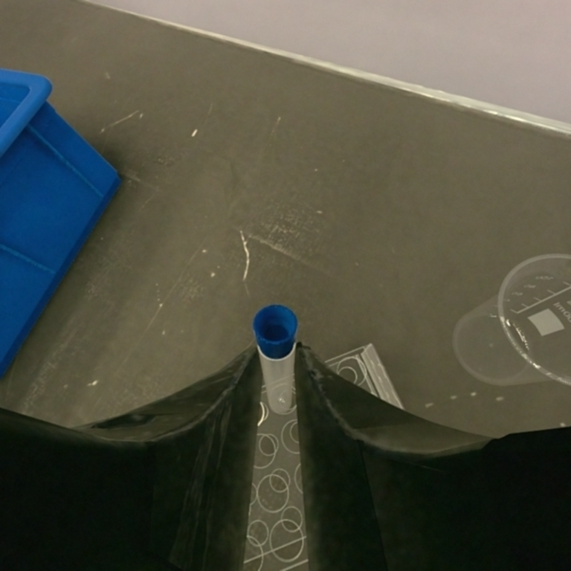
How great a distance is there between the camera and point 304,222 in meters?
0.24

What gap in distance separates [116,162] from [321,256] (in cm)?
20.6

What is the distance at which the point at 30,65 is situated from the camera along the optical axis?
34.7 cm

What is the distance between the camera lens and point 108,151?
285 millimetres

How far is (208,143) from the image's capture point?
277 millimetres

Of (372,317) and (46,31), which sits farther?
(46,31)

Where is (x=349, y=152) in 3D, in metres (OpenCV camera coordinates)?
(0.053, -0.109, 0.257)

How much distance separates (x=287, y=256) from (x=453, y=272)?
0.374 feet

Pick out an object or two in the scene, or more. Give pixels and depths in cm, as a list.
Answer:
- test tube (280, 392): 12.5 cm

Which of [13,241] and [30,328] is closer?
[13,241]

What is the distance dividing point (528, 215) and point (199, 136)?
26.9 centimetres

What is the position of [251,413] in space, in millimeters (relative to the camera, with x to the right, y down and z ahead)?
(-10, 37, 91)

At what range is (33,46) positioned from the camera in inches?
14.15

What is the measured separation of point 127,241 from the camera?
0.810 ft

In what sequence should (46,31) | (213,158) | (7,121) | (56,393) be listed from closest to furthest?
(7,121), (56,393), (213,158), (46,31)

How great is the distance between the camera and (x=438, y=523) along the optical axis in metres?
0.02

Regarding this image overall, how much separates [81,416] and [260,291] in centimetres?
14.0

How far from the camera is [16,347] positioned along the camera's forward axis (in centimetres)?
22.0
